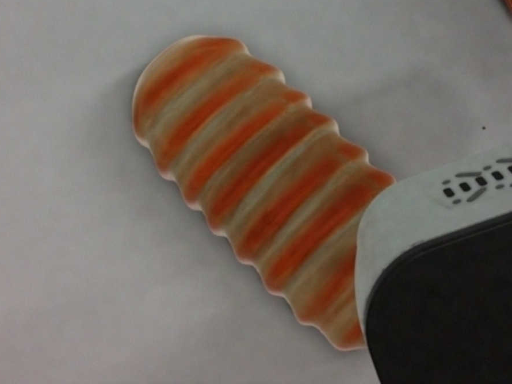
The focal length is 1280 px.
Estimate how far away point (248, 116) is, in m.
0.486
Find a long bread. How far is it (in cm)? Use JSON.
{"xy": [264, 206], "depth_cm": 47.8}
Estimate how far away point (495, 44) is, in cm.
52.6
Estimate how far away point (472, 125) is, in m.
0.519
